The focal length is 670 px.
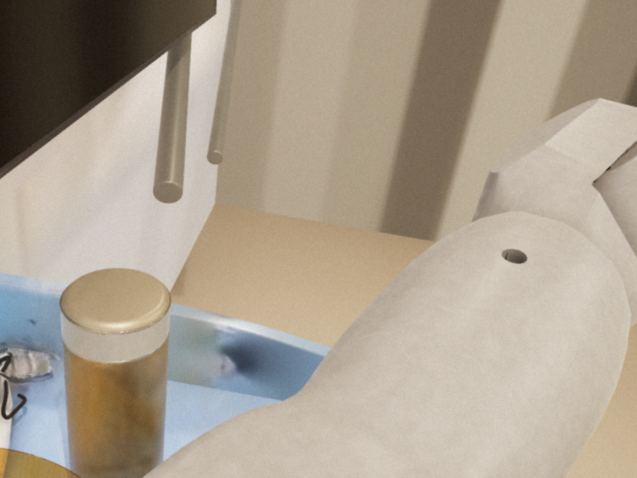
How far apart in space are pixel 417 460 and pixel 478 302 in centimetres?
7.1

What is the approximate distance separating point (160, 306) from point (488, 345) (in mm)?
251

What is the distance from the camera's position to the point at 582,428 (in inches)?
9.80

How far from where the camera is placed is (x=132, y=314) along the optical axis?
0.41 meters

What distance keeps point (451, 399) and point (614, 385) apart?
0.10 meters

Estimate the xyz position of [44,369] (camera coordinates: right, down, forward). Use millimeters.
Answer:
(-256, 122, 621)

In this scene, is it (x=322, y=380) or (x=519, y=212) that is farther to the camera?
(x=519, y=212)

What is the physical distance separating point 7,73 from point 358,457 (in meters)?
0.54

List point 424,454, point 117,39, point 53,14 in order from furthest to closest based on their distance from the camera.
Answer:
point 117,39 → point 53,14 → point 424,454

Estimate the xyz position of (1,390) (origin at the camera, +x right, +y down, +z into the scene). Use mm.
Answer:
(-282, 134, 588)

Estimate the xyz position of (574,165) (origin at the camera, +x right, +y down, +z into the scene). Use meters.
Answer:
(0.131, -0.038, 0.343)

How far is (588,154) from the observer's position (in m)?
0.35

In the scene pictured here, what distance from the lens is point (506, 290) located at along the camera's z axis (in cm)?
25.7

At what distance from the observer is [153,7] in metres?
0.97

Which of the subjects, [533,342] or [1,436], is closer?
[533,342]

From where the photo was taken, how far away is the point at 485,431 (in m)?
0.21

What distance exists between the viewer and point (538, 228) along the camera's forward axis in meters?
0.30

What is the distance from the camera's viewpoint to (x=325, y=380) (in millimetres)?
232

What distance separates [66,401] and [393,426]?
0.32 meters

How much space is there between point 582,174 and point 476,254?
0.10 meters

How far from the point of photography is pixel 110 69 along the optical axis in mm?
844

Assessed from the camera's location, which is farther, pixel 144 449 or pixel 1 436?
pixel 1 436

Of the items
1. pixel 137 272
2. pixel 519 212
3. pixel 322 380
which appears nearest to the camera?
pixel 322 380
